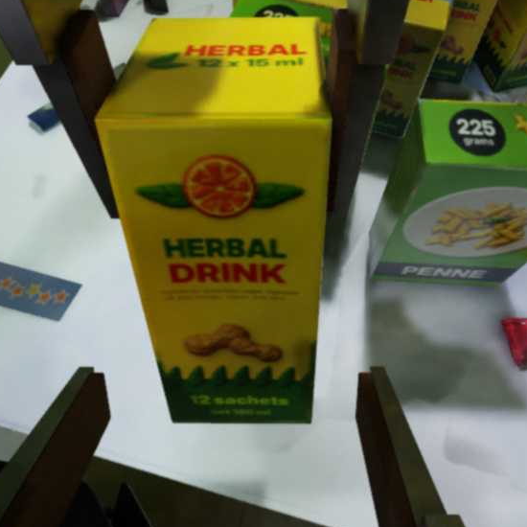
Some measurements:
<question>How far off is point 46,111 from the fingertips in each gripper direction? Round it. Answer in a sentence.</question>
<answer>Your fingertips get to point 46,111 if you move the hand 19 cm left, 4 cm up and 32 cm forward.</answer>
<question>What's the along-axis gap between the gripper tips and the blue printed strip at 24,296? Round it. Answer in a sentence.</question>
<answer>Counting only the direction the gripper points, the blue printed strip at 24,296 is ahead of the jaw tips by 20 cm.</answer>
<question>Okay so which is closer to the fingers, point 246,398 or point 485,8? Answer in a sentence.</question>
<answer>Of the two candidates, point 246,398 and point 485,8, the one nearest the TCP is point 246,398.</answer>
